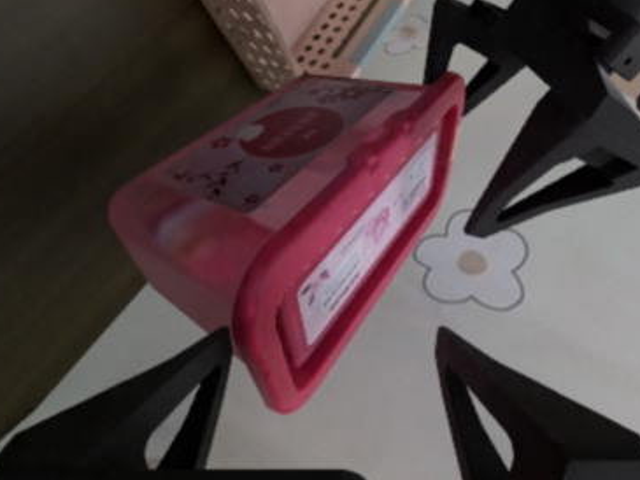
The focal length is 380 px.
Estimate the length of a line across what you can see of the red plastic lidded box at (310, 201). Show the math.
Real size ≈ 16.8 cm
Opposite edges: (189, 317), (446, 71)
Apparent size = √((446 − 189)² + (317 − 71)²) = 356 px
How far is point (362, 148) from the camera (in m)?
0.147
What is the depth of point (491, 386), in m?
0.098
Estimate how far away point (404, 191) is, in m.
0.201
